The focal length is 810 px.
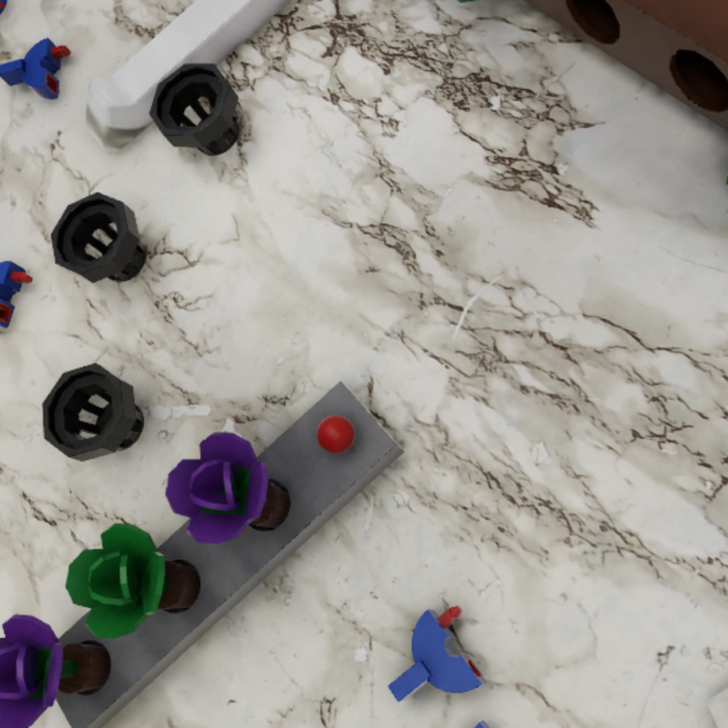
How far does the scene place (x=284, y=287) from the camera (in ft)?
1.444

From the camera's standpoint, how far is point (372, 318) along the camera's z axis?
0.419 meters

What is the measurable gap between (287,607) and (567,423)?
15.9 cm

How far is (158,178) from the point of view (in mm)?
489

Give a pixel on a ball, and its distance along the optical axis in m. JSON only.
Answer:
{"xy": [331, 429], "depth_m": 0.372}

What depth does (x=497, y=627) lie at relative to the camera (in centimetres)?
35.4

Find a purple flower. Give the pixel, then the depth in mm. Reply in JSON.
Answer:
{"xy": [209, 494], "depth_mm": 341}

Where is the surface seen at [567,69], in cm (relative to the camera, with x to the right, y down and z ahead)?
(10.8, -15.6, 43.1)

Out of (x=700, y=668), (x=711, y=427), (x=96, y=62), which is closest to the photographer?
(x=700, y=668)

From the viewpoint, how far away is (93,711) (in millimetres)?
380

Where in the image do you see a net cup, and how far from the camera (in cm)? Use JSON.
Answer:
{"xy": [191, 78], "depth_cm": 46.4}

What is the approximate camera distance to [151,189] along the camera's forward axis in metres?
0.488

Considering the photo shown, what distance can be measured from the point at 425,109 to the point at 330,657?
11.44 inches

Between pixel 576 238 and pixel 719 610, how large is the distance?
0.183 meters

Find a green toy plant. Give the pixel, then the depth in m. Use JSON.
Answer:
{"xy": [119, 577], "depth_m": 0.347}

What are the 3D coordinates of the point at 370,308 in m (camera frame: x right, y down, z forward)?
(0.004, -0.029, 0.421)

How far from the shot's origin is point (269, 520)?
37.3 cm

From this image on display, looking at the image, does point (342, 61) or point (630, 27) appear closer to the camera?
point (630, 27)

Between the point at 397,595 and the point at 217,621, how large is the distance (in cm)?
9.0

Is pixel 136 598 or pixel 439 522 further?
pixel 439 522

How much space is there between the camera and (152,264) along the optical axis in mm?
471
